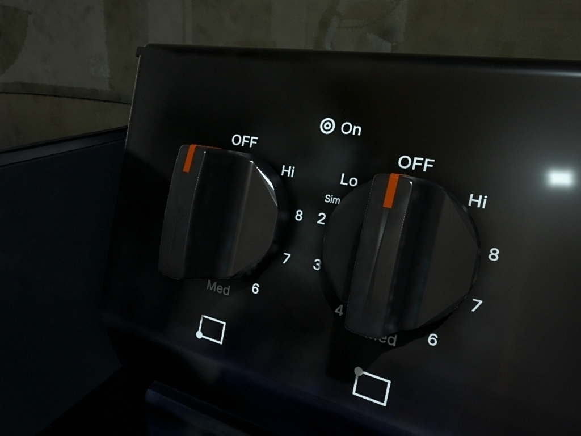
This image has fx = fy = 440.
How far does the camera sit from pixel (363, 79)? Answer in a sentence.
It's roughly 6.5 inches from the lens.
Tell me the distance between the camera and pixel (517, 1). Answer in a sentence.
That's 9.1 inches.
How far is pixel (6, 22) located from pixel (517, 1)? Tell me briefly.
Looks like 17.0 inches.
Where along the depth axis is pixel (68, 265), counting from the camera? Tell me briefly.
Close to 8.4 inches.
what depth is pixel (46, 230) at
Tell me briefly.
Estimated at 7.8 inches.
Pixel (6, 22) — depth? Answer in a sentence.
The depth is 16.2 inches.
Would pixel (536, 43) be farther from the viewpoint than pixel (303, 417)?
yep
Compute the norm of the vector from pixel (303, 417) to pixel (46, 230). Tell me briefly.
Somewhere around 5.5 inches.
